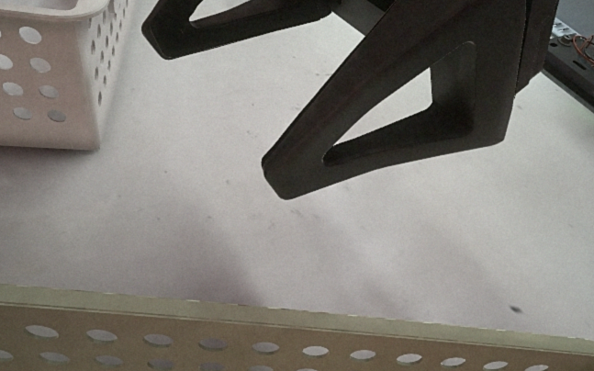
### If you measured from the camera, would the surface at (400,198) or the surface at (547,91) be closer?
surface at (400,198)

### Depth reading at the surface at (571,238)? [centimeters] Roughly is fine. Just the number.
28

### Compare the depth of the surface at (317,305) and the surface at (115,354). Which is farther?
surface at (317,305)

